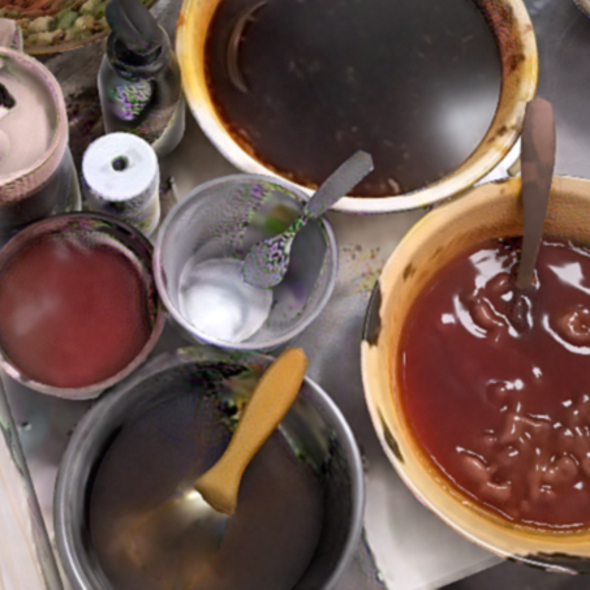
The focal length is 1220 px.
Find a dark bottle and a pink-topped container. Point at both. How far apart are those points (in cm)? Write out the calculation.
Dark bottle: pixel (150, 61), depth ≈ 71.0 cm
Pink-topped container: pixel (13, 158), depth ≈ 65.5 cm
Gap in the image plane ≈ 8.6 cm
Depth gap = 71.0 − 65.5 = 5.5 cm
Total distance = √(gap in the image plane² + depth gap²) = √(8.6² + 5.5²) = 10.2 cm
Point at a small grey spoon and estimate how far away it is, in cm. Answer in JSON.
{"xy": [258, 265], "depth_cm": 74.9}
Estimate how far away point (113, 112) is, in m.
0.74
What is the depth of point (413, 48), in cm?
80.0
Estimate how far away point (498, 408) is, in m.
0.72
